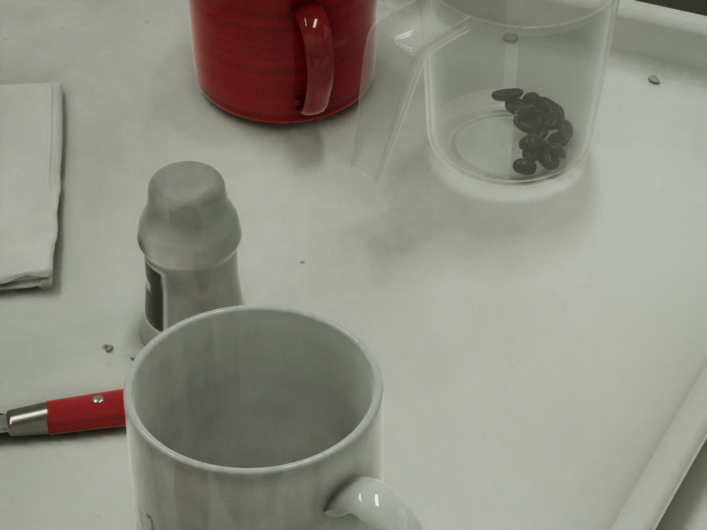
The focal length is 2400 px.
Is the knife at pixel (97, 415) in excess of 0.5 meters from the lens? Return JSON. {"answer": true}
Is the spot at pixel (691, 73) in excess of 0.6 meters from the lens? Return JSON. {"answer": true}
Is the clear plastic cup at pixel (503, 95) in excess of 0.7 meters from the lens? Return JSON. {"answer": true}
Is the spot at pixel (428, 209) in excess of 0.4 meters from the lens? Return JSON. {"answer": true}
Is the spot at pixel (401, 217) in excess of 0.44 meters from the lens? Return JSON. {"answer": true}
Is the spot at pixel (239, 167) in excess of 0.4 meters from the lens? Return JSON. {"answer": true}
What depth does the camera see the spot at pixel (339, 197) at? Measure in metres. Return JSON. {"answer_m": 0.988}
